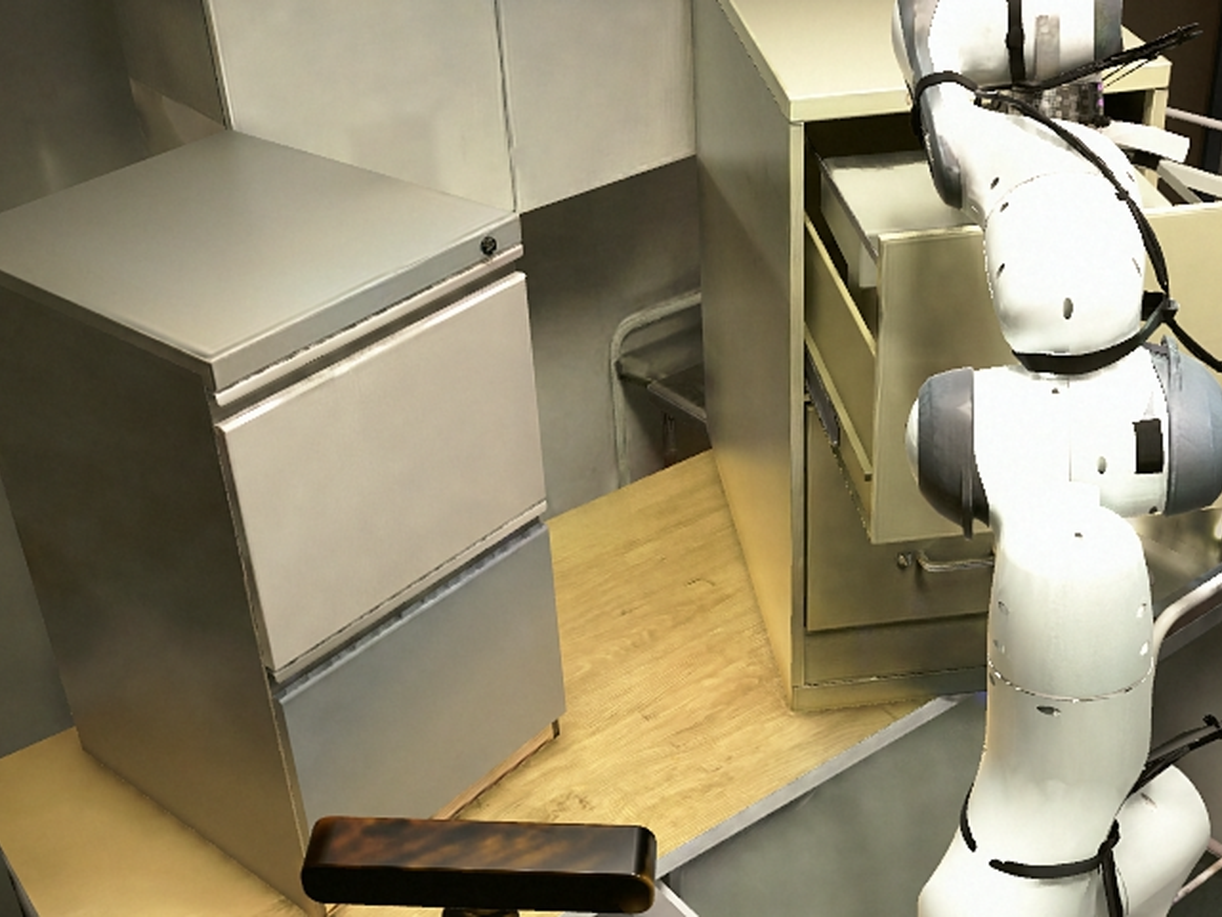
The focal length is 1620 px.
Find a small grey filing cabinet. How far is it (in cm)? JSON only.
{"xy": [363, 619], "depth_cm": 161.3}
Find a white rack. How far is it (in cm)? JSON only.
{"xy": [1213, 845], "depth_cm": 282.4}
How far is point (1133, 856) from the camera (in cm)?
116.6
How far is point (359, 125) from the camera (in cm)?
198.1
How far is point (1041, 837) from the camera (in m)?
1.115
